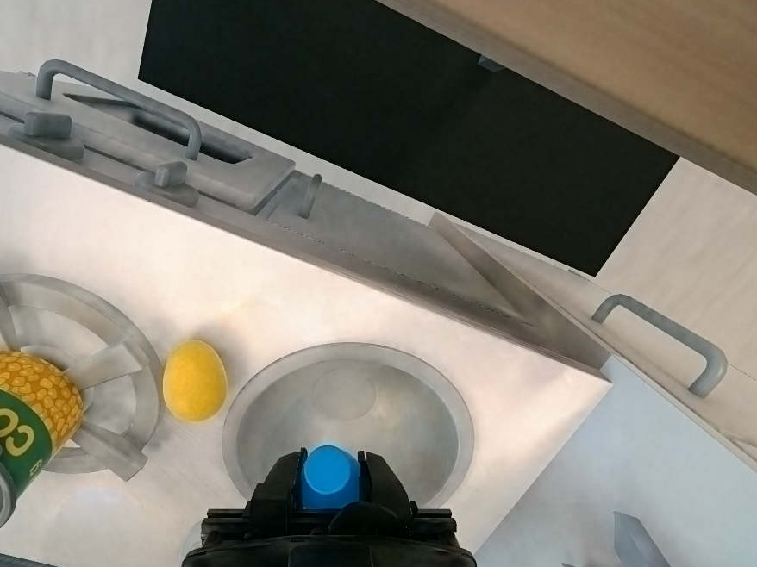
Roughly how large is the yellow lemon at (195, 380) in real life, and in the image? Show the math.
True size ≈ 4.2 cm
Edges: (195, 340), (195, 422)
Size in the image = 422 - 340 = 82 px
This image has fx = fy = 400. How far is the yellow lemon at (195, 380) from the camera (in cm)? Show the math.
Depth = focal length × true size / size in the image = 400 × 4.2 / 82 = 20.5 cm
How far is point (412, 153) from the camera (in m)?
0.643
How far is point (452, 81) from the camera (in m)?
0.602
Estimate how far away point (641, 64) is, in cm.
9.5
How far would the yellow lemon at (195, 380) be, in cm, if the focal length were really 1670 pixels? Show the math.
Depth = focal length × true size / size in the image = 1670 × 4.2 / 82 = 85.5 cm
